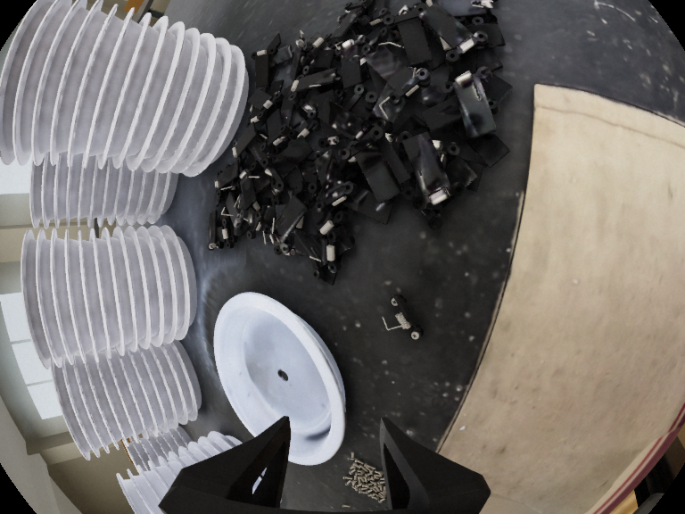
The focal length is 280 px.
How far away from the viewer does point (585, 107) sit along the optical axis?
0.318 ft

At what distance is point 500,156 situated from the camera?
13.3cm

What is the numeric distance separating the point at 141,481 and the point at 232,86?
1.666 feet

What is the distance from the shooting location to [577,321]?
112mm

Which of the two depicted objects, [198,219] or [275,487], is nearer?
[275,487]

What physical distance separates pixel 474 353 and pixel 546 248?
0.254ft

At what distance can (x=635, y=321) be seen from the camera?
89mm

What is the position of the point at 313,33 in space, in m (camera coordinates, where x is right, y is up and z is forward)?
(-0.028, 0.217, 0.205)

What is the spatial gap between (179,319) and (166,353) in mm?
88

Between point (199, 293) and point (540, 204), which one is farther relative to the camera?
point (199, 293)

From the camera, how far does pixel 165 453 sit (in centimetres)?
40.3

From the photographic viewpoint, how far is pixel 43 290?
0.166 metres

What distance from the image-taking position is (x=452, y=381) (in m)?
0.161

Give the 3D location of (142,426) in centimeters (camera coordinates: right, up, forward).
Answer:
(-31.1, -26.4, 28.9)

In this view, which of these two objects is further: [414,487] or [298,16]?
[298,16]

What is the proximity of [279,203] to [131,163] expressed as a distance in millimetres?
190

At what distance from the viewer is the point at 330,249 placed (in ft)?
0.605
